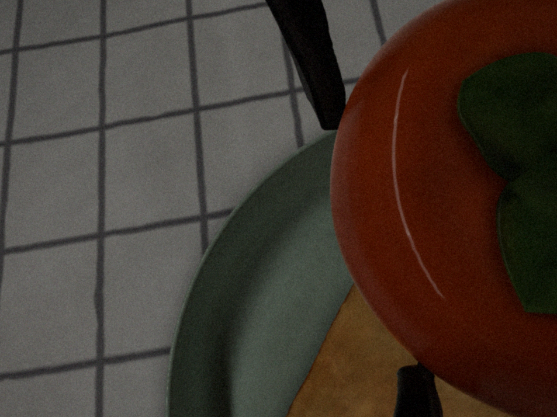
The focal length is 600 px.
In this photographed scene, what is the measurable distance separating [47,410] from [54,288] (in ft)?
0.138

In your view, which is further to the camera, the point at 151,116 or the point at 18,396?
the point at 151,116

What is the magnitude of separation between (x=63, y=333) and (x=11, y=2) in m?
0.163

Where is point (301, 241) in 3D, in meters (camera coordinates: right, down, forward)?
(0.008, 0.012, 0.211)

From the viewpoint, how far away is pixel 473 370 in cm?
9.2

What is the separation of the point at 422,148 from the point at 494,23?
0.024 m

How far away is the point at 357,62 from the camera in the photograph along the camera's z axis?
240 mm

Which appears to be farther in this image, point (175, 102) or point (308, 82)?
point (175, 102)

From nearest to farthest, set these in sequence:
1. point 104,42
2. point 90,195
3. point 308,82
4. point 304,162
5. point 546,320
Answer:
1. point 546,320
2. point 308,82
3. point 304,162
4. point 90,195
5. point 104,42

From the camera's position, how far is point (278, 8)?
0.105m

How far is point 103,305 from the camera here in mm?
217

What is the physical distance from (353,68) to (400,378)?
0.531 ft

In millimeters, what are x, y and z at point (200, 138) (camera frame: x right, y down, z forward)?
(-31, -28, 238)

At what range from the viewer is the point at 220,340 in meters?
0.200

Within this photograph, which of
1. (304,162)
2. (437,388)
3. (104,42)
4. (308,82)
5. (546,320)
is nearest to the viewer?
(546,320)

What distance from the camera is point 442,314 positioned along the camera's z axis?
89mm

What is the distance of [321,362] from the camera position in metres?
0.173

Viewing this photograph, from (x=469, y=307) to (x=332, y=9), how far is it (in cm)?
19.2

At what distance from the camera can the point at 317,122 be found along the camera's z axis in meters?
0.231

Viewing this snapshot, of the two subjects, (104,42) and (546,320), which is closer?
(546,320)

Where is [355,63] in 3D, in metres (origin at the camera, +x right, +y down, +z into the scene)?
(0.031, -0.058, 0.240)

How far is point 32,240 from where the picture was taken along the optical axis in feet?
0.761

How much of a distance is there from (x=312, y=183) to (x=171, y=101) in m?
0.074
